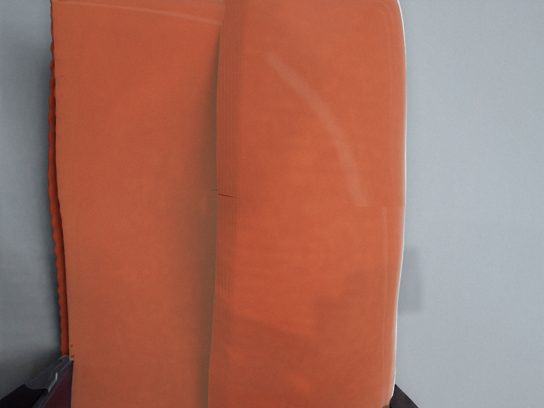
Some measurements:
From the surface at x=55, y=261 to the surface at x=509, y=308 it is 13.4 cm.
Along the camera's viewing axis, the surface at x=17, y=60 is 10.3 cm out.
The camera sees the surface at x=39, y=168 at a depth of 10.5 cm.
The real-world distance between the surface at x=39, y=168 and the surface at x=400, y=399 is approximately 9.9 cm.
